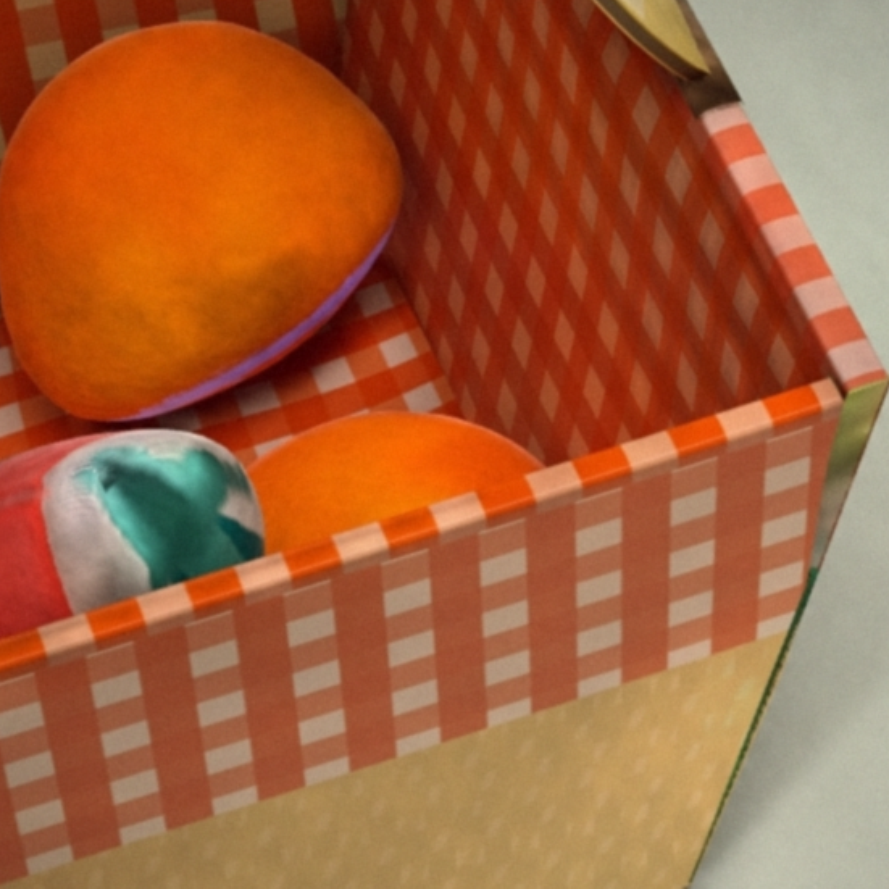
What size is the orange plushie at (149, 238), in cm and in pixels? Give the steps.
Physical size ≈ 5.4 cm
Endpoints: (22, 366), (323, 66)
Size in the image = √((323 − 22)² + (366 − 66)²) = 425 px
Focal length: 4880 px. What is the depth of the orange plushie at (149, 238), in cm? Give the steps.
Depth = focal length × physical size / size in the image = 4880 × 5.4 / 425 = 62.0 cm
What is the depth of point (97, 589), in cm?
51.2
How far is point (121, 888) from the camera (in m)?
0.544
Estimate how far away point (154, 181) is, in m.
0.605
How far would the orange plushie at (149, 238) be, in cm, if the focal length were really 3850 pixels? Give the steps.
Depth = focal length × physical size / size in the image = 3850 × 5.4 / 425 = 48.9 cm
